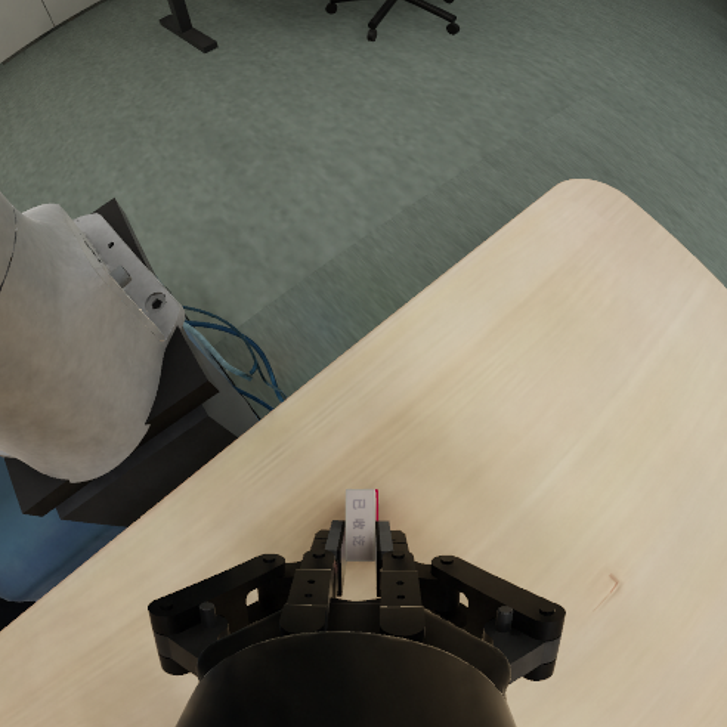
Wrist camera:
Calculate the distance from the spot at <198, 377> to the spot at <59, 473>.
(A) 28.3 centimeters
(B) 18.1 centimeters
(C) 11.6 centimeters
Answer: (C) 11.6 centimeters
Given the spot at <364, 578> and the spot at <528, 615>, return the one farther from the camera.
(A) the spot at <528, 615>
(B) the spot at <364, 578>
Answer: (B) the spot at <364, 578>
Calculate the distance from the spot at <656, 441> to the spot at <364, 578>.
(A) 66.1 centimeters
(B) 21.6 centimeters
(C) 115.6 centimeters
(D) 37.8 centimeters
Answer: (B) 21.6 centimeters
